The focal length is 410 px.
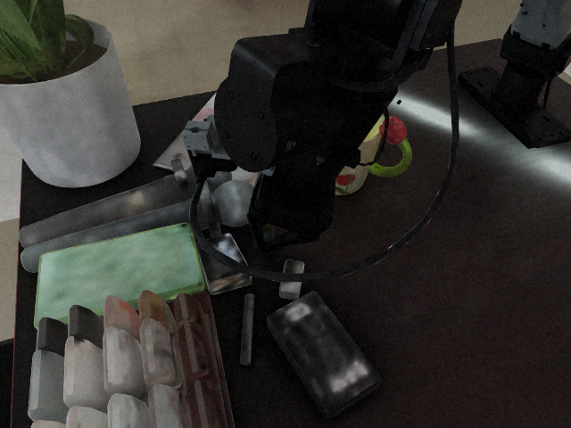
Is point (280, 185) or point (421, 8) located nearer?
point (421, 8)

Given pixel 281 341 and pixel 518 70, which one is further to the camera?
pixel 518 70

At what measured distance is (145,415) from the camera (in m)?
0.308

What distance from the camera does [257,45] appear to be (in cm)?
21.6

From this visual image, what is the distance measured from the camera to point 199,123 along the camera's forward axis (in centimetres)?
31.5

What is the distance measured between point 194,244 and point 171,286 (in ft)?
0.169

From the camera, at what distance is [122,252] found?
1.343 feet

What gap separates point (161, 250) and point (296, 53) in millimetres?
265

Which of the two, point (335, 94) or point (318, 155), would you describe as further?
point (318, 155)

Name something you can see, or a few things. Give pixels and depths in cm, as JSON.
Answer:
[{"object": "black flat case", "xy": [318, 368], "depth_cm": 35.7}]

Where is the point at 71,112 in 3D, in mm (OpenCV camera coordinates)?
(-229, -109, 435)

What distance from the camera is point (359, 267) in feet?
0.785

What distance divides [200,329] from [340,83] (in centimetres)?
23.7

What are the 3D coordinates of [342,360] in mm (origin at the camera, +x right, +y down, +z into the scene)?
(51, 131, 363)

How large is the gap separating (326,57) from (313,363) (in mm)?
258

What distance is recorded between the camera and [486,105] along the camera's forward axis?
2.135ft

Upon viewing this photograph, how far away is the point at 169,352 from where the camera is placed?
1.068 feet

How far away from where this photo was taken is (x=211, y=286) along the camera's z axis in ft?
1.344
